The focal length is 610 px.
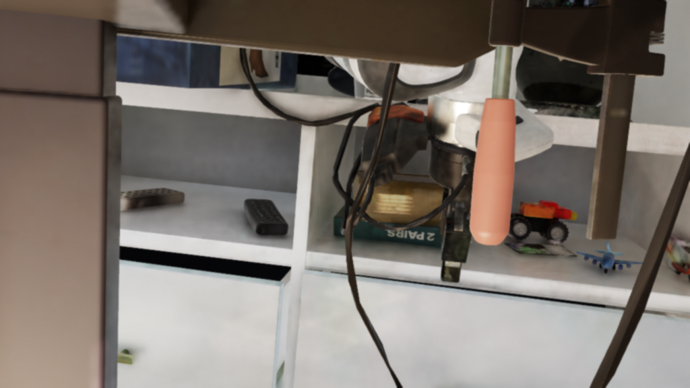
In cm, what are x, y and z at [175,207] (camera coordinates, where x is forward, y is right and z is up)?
(101.7, -28.5, -2.2)

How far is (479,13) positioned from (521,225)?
64.2 cm

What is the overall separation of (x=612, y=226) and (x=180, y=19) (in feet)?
0.867

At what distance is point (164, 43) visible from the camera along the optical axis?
2.234ft

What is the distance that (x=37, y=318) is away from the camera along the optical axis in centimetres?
31.5

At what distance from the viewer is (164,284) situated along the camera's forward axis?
798mm

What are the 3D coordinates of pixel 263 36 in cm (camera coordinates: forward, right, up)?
(35.2, -4.7, 9.1)

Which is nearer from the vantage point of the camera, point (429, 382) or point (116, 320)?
point (116, 320)

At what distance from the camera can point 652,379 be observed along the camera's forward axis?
739mm

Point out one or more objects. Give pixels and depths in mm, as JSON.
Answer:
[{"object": "short remote control", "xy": [147, 197], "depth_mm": 985}, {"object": "long remote control", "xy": [263, 225], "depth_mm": 861}, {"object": "picture card", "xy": [556, 248], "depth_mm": 934}, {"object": "toy truck", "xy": [535, 217], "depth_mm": 981}]

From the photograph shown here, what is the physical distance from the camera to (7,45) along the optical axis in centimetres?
29.2

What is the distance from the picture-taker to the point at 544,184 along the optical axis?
1.186 m

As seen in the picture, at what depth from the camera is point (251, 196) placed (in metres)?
1.181

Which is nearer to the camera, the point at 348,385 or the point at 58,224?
the point at 58,224

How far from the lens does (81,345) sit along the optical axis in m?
0.321

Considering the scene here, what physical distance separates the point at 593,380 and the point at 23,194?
313 millimetres

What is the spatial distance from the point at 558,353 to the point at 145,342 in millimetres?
538
